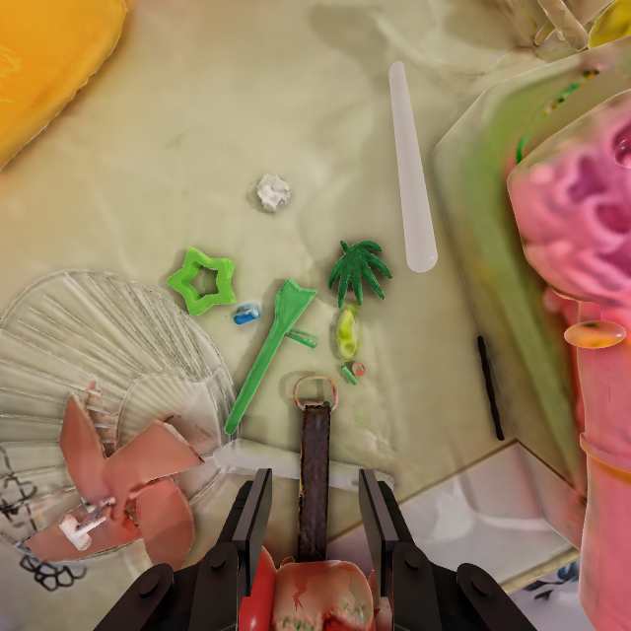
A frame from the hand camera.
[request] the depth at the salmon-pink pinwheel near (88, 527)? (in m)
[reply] I'd estimate 0.136m.
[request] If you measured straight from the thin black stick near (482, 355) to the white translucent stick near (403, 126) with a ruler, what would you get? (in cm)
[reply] The distance is about 16.9cm.
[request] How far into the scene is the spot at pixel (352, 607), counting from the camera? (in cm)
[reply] Somewhere near 12.0cm.
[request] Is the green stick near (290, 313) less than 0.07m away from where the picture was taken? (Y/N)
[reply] N
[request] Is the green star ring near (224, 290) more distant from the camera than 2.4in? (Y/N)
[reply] Y
